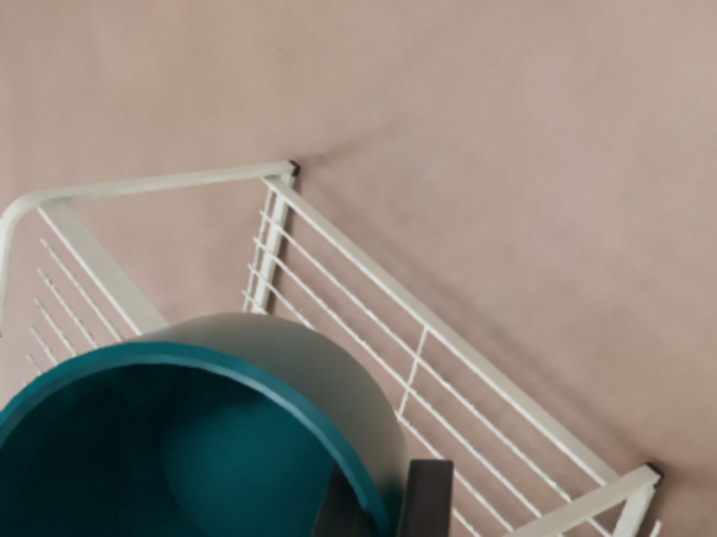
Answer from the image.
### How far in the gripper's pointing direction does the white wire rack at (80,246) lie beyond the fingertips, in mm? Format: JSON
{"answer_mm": 329}

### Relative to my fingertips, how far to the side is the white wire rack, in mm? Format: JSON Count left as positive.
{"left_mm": 176}

